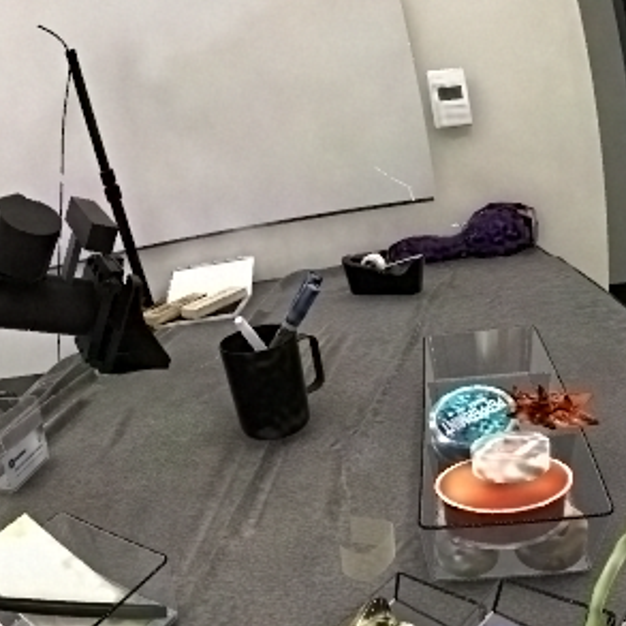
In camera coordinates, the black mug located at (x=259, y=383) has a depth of 549 mm.
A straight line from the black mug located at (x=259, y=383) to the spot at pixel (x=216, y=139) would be 789 mm long.
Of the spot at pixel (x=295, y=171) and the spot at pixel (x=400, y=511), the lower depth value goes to the spot at pixel (x=400, y=511).
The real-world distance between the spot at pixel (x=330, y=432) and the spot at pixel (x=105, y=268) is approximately 283 mm.
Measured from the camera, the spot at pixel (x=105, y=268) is 501 mm away.
